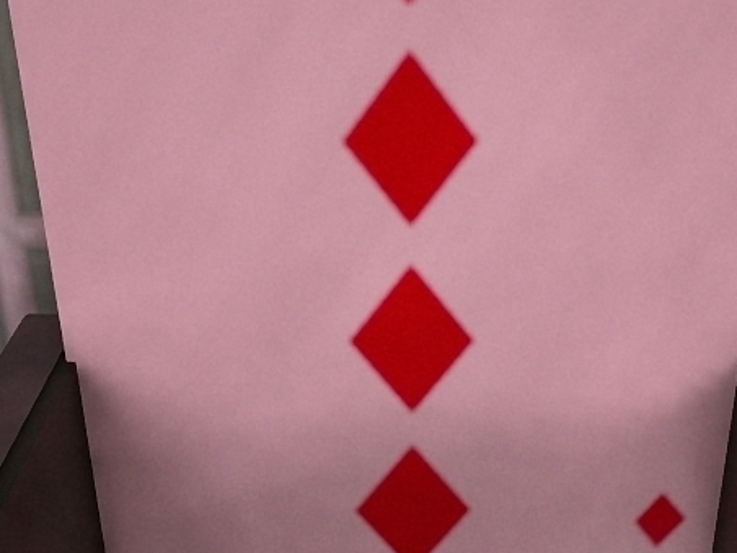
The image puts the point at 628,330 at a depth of 9.9 cm.
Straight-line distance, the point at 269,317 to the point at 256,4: 2.5 cm.
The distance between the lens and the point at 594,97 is 8.9 cm.
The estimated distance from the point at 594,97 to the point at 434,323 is 2.2 cm.
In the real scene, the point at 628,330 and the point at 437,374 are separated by 1.6 cm, point to point.
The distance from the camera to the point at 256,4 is 8.7 cm.
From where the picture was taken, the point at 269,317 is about 9.9 cm away.
